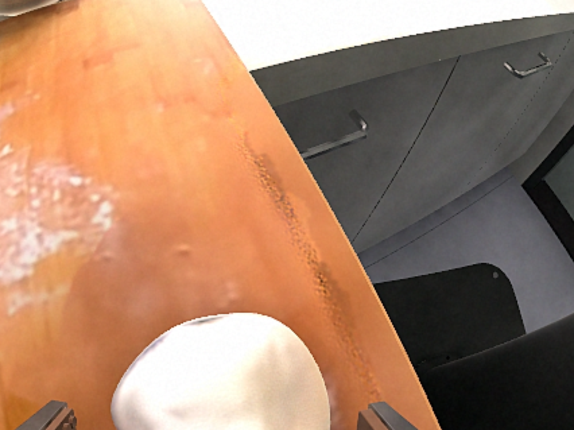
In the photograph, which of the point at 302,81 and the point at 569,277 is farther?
the point at 569,277

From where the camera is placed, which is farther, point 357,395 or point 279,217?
point 279,217

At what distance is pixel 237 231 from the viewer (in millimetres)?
144

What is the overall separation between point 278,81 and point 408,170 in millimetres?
430

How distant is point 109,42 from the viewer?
192mm

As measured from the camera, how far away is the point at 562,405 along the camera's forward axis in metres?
0.23

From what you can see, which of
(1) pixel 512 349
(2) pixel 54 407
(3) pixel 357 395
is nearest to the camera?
(2) pixel 54 407

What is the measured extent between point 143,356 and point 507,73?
2.095 ft

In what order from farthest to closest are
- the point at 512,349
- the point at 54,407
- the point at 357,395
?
the point at 512,349 → the point at 357,395 → the point at 54,407

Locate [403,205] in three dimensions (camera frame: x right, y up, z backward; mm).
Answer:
(253, 16, -788)

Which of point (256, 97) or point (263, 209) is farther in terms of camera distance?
point (256, 97)

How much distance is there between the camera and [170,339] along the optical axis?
9.7 cm

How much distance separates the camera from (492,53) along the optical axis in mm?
427

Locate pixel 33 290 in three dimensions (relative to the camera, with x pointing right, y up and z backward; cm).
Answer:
(-9.5, -3.2, -11.7)

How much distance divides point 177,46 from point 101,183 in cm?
10.2

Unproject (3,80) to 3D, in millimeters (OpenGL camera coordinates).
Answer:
(-169, 79, -167)

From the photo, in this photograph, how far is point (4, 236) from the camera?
125 millimetres

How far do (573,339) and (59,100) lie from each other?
41.7cm

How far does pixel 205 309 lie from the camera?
12.7 centimetres

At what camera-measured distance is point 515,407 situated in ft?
0.94

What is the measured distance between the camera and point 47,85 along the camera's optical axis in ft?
0.55

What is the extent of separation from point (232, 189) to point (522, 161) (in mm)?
1466

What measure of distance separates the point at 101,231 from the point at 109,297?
0.03 m
